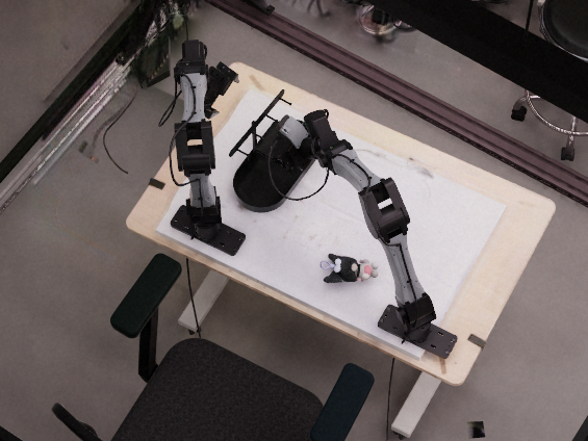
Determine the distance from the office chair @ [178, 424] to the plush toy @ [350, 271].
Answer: roughly 61 cm
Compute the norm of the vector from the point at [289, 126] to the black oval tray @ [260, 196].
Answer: roughly 26 cm
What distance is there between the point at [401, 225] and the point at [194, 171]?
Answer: roughly 53 cm
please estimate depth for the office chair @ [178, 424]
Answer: roughly 414 cm
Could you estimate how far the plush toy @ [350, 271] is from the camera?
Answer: roughly 408 cm
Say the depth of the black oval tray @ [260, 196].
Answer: roughly 423 cm
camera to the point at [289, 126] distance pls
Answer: roughly 406 cm
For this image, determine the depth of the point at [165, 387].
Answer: roughly 419 cm
